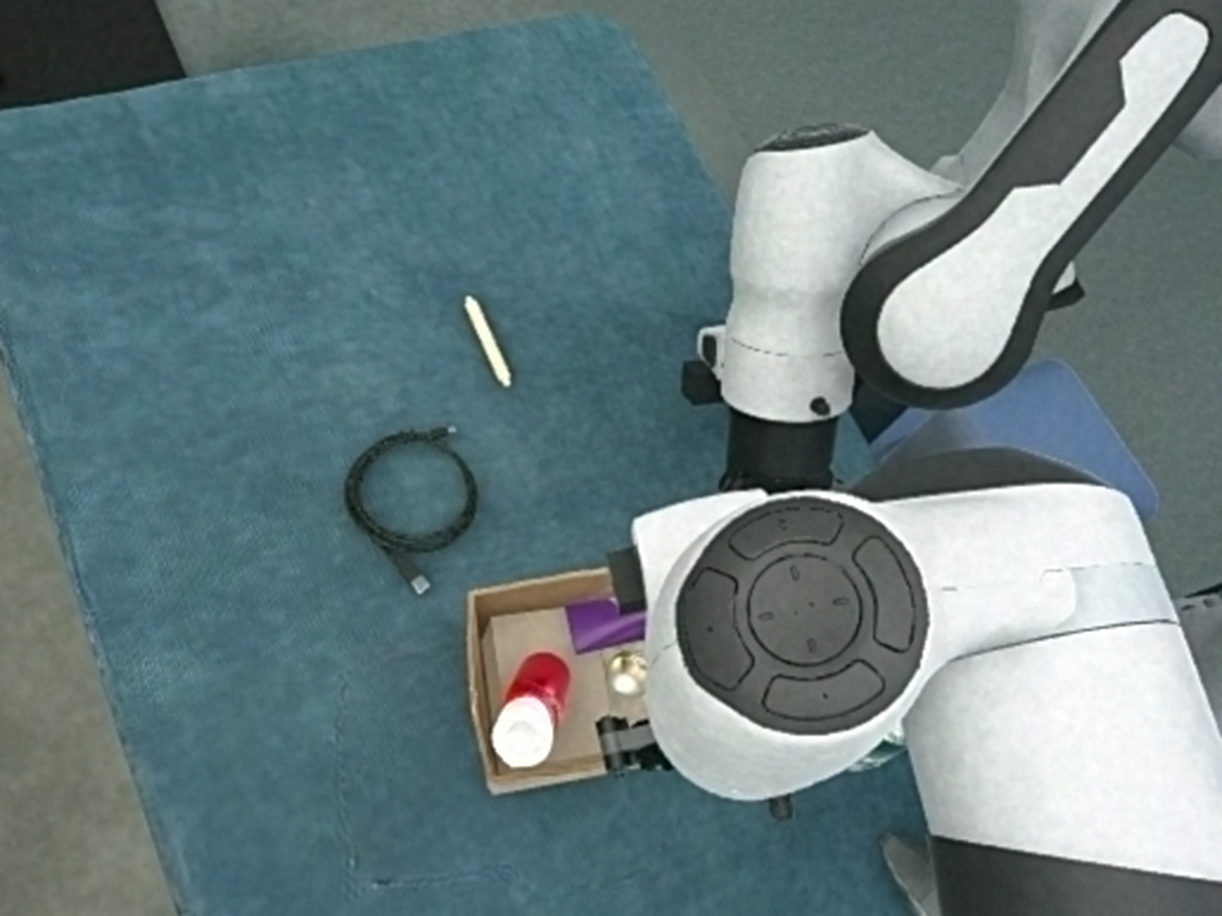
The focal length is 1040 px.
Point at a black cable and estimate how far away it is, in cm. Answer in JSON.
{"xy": [354, 509], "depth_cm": 89.5}
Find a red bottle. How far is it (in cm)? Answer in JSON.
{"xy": [537, 668], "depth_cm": 74.7}
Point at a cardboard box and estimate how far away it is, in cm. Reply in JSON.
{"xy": [489, 603], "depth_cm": 76.0}
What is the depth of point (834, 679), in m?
0.286
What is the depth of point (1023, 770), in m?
0.313
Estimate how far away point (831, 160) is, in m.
0.606
